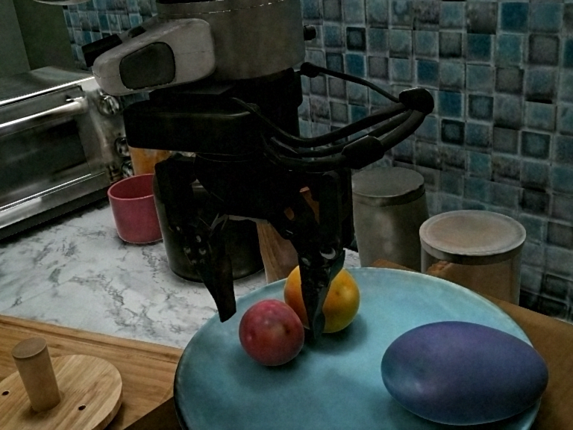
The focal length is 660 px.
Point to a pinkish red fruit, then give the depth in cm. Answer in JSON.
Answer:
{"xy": [280, 340], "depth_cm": 48.6}

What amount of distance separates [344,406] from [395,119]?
20.8 centimetres

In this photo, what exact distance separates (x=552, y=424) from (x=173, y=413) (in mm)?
260

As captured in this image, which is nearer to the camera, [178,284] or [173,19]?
[173,19]

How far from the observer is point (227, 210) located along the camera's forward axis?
0.468 m

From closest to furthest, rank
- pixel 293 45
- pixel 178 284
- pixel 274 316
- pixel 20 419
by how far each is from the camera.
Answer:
1. pixel 293 45
2. pixel 274 316
3. pixel 20 419
4. pixel 178 284

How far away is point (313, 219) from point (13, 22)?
3.994ft

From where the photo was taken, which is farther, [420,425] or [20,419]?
[20,419]

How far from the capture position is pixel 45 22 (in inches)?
53.38

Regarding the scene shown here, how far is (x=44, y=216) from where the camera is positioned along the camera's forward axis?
44.03 inches

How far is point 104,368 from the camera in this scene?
0.684m

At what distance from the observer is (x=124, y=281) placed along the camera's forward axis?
93.8cm

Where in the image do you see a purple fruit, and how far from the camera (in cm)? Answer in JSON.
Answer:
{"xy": [465, 366], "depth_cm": 40.9}

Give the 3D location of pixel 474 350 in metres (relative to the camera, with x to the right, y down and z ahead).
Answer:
(0.118, 0.085, 0.416)

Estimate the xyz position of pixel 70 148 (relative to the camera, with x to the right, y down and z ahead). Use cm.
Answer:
(-36.7, -11.4, 112.8)

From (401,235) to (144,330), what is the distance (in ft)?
1.104

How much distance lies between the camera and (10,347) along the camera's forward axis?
78.2 centimetres

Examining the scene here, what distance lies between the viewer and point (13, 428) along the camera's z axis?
0.615 meters

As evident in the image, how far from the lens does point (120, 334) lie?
0.819 m
